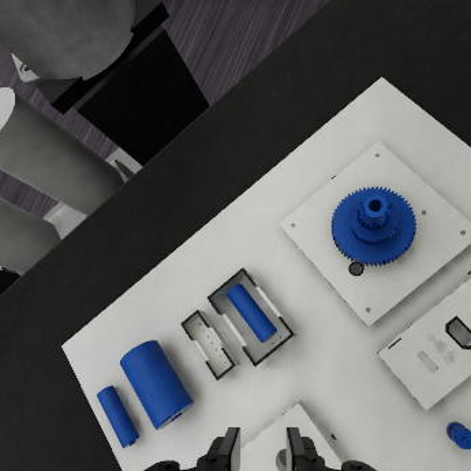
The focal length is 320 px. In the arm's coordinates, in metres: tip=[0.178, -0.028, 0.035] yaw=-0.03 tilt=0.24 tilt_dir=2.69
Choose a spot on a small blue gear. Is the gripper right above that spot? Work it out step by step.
Small blue gear: at (372, 205)
Where the gripper would land: (282, 423)
Gap right in the image ≈ 0.069 m
Gap up in the image ≈ 0.149 m
Image right, in the arm's axes = (cos(yaw), sin(yaw)) = (cos(-0.03), sin(-0.03)) = (1.000, -0.030)
Image up, in the arm's axes = (-sin(yaw), cos(yaw)) = (0.030, 1.000)
Move = gap right · image right + gap up · image up = 0.069 · (1.000, -0.030) + 0.149 · (0.030, 1.000) = (0.073, 0.147) m
Goal = tip + move = (0.178, -0.028) + (0.073, 0.147) = (0.251, 0.119) m
Length of the move = √(0.073² + 0.147²) = 0.164 m
Lined up (within 0.02 m)? 0.164 ≥ 0.02, so no
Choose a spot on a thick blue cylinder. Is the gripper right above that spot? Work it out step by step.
Thick blue cylinder: at (154, 367)
Where the gripper would land: (282, 423)
Gap right in the image ≈ -0.097 m
Gap up in the image ≈ 0.037 m
Image right, in the arm's axes = (cos(yaw), sin(yaw)) = (cos(-0.03), sin(-0.03)) = (1.000, -0.030)
Image up, in the arm's axes = (-sin(yaw), cos(yaw)) = (0.030, 1.000)
Move = gap right · image right + gap up · image up = -0.097 · (1.000, -0.030) + 0.037 · (0.030, 1.000) = (-0.096, 0.040) m
Goal = tip + move = (0.178, -0.028) + (-0.096, 0.040) = (0.082, 0.012) m
Length of the move = √((-0.096)² + 0.040²) = 0.104 m
Lined up (within 0.02 m)? 0.104 ≥ 0.02, so no
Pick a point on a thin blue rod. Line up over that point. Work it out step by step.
Thin blue rod: at (124, 433)
Where the gripper would land: (282, 423)
Gap right in the image ≈ -0.128 m
Gap up in the image ≈ -0.015 m
Image right, in the arm's axes = (cos(yaw), sin(yaw)) = (cos(-0.03), sin(-0.03)) = (1.000, -0.030)
Image up, in the arm's axes = (-sin(yaw), cos(yaw)) = (0.030, 1.000)
Move = gap right · image right + gap up · image up = -0.128 · (1.000, -0.030) + (-0.015) · (0.030, 1.000) = (-0.128, -0.011) m
Goal = tip + move = (0.178, -0.028) + (-0.128, -0.011) = (0.050, -0.039) m
Length of the move = √((-0.128)² + (-0.011)²) = 0.128 m
Lined up before moving (within 0.02 m)? 0.128 ≥ 0.02, so no
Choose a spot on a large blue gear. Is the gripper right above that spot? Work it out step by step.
Large blue gear: at (391, 247)
Where the gripper would land: (282, 423)
Gap right in the image ≈ 0.082 m
Gap up in the image ≈ 0.125 m
Image right, in the arm's axes = (cos(yaw), sin(yaw)) = (cos(-0.03), sin(-0.03)) = (1.000, -0.030)
Image up, in the arm's axes = (-sin(yaw), cos(yaw)) = (0.030, 1.000)
Move = gap right · image right + gap up · image up = 0.082 · (1.000, -0.030) + 0.125 · (0.030, 1.000) = (0.086, 0.123) m
Goal = tip + move = (0.178, -0.028) + (0.086, 0.123) = (0.264, 0.095) m
Length of the move = √(0.086² + 0.123²) = 0.150 m
Lined up (within 0.02 m)? 0.150 ≥ 0.02, so no
